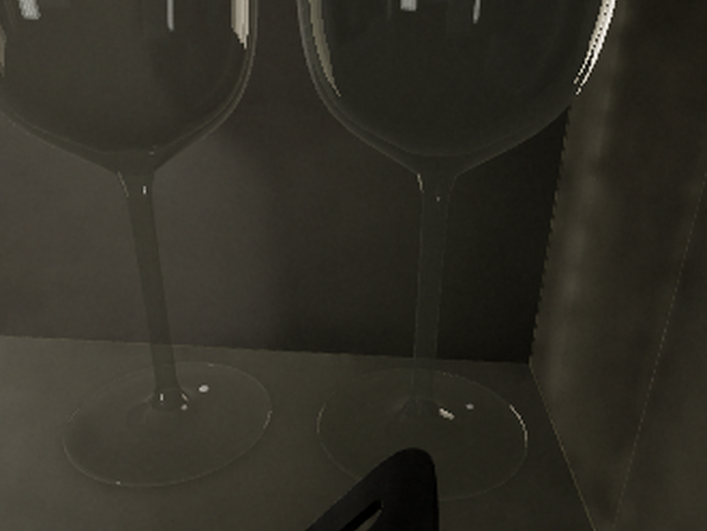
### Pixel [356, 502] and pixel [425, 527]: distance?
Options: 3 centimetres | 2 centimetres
3 centimetres

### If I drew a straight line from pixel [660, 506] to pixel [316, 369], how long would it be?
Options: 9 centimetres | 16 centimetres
16 centimetres

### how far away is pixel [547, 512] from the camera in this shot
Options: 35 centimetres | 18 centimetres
18 centimetres

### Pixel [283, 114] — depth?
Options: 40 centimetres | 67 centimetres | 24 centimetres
24 centimetres

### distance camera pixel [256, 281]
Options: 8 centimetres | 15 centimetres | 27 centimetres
27 centimetres

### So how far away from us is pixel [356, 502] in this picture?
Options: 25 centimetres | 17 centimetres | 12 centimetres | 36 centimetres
12 centimetres

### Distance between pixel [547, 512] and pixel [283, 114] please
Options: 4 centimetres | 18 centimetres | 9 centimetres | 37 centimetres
18 centimetres

